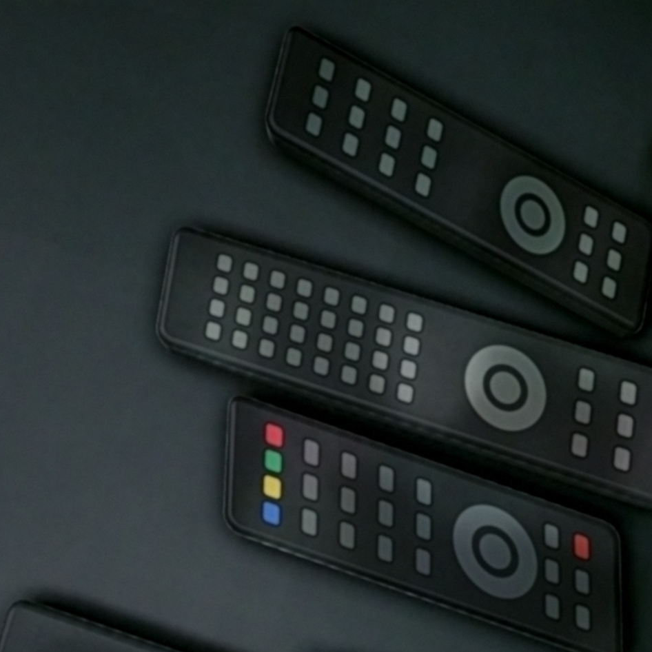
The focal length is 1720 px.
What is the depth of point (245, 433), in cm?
62.5
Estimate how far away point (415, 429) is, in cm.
62.8
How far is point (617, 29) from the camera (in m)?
0.660
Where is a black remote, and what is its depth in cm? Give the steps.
Pixel: (524, 418)
Opposite edges: (401, 428), (442, 304)
Size in the image = sqrt((442 - 401)^2 + (428 - 304)^2) = 131 px
Real size: about 4.8 cm
Depth = focal length * real size / size in the image = 1720 * 4.8 / 131 = 63.0 cm
